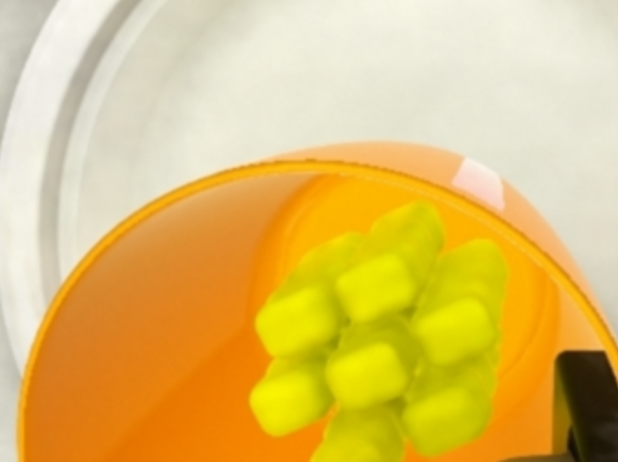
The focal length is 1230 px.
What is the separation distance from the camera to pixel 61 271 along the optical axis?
0.262m

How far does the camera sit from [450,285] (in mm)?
189

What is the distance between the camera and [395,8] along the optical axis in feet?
0.805

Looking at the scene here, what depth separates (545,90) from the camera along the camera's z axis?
243 mm

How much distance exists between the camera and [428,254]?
192 mm

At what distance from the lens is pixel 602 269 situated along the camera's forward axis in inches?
9.84

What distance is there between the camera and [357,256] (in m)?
0.188

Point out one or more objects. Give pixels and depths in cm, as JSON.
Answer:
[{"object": "yellow-green lumpy toy", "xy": [401, 232], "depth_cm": 19.0}]

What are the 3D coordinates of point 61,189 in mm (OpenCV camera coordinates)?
(-50, -9, 258)

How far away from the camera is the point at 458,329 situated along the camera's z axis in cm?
17.8

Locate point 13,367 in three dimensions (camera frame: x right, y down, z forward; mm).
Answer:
(-66, 30, 286)
